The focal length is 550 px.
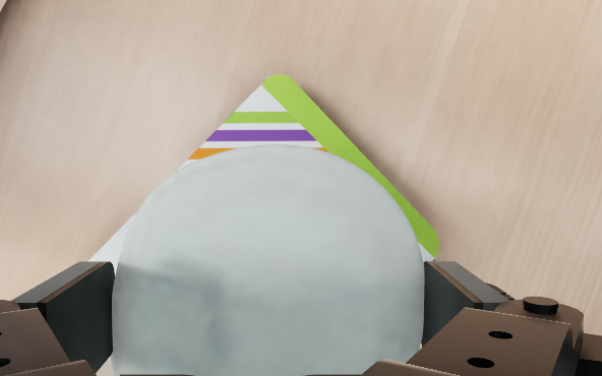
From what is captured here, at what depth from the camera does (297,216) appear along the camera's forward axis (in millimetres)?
126

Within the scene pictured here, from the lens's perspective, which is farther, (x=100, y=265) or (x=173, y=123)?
(x=173, y=123)

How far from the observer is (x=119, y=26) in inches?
10.14

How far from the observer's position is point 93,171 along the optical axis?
0.263 m

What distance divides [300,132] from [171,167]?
68 mm

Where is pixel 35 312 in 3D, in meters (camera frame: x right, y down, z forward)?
(-0.033, 0.015, 0.067)

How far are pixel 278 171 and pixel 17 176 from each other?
188 millimetres

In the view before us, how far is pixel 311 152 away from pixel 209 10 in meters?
0.160

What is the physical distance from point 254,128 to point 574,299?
0.180 metres

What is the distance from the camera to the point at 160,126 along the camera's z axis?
0.262 meters

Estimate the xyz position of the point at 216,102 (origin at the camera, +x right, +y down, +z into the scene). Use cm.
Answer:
(-4.0, -4.1, 26.2)

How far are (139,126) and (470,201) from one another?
16.4cm

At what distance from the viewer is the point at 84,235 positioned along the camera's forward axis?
0.870 ft

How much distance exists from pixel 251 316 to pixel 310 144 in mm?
122

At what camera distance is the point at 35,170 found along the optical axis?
10.29 inches

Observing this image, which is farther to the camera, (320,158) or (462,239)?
(462,239)

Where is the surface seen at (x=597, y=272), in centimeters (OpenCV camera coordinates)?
(14.6, 4.2, 27.7)

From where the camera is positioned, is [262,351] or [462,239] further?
[462,239]

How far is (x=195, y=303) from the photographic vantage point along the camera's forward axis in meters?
0.128

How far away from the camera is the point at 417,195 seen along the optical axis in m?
0.270

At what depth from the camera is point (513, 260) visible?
10.81 inches
